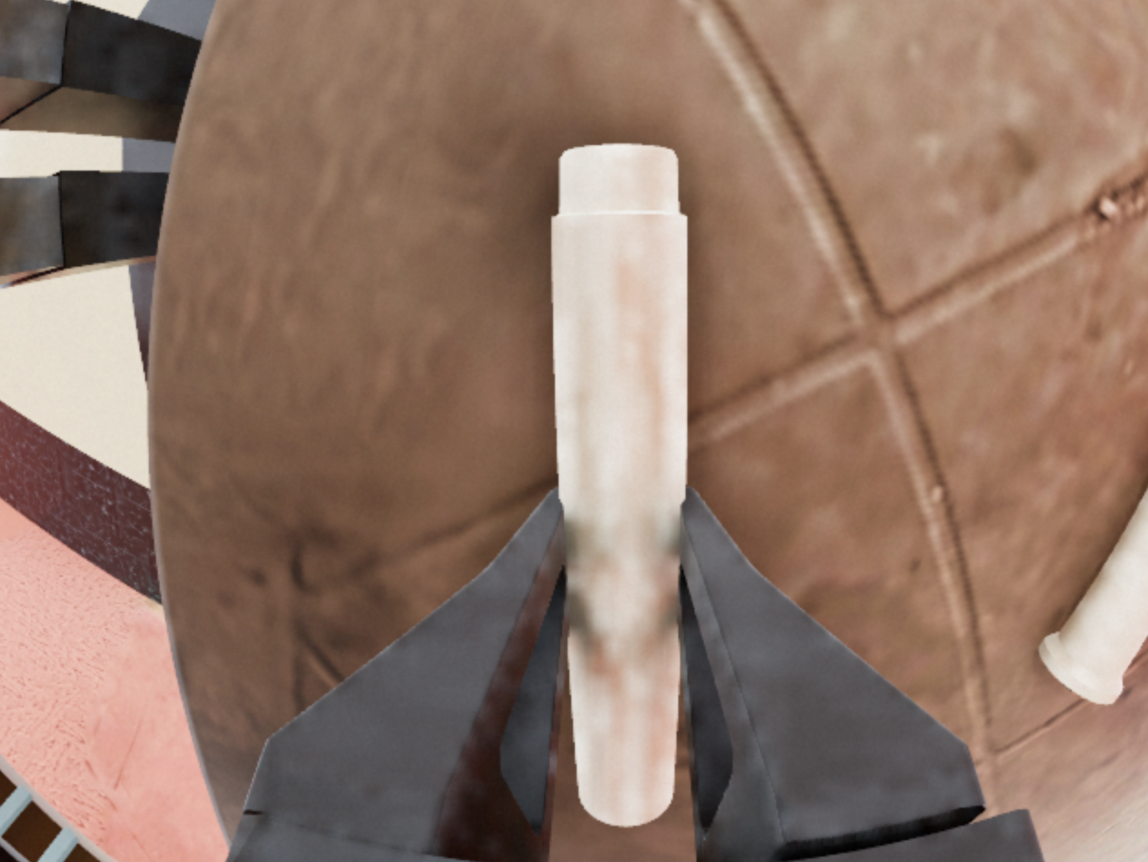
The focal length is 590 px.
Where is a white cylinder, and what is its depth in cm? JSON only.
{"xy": [633, 478], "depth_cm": 9.3}
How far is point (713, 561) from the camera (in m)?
0.079
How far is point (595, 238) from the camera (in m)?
0.085
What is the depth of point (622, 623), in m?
0.100
